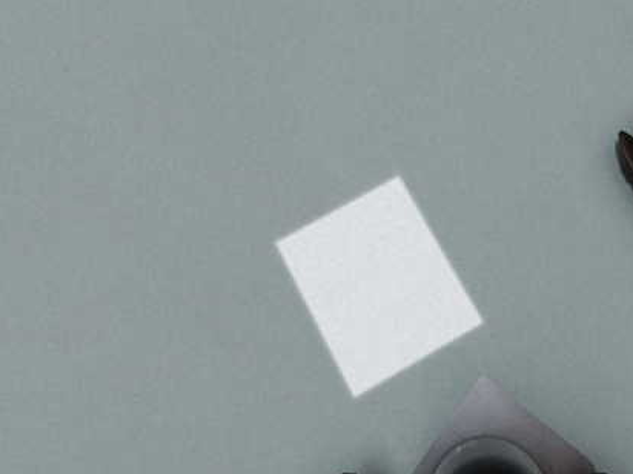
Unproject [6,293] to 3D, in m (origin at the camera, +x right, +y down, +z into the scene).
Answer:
(-0.070, 0.012, 0.152)

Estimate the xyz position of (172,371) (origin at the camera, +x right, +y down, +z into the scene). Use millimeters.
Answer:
(-30, 30, 139)

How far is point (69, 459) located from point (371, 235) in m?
0.084

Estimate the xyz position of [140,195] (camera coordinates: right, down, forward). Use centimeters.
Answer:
(-4.0, -1.1, 14.9)

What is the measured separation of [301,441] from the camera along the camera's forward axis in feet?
0.426

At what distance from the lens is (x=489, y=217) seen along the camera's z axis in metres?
0.128

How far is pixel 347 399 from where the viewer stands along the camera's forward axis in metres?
0.129

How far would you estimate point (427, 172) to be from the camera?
5.26 inches

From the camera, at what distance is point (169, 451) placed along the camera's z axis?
136mm

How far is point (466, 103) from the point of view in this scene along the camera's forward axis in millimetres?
134

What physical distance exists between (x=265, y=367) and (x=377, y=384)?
0.086 ft

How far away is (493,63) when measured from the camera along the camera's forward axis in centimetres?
13.5

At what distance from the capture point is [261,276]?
138mm

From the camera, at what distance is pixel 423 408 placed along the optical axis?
0.125 metres
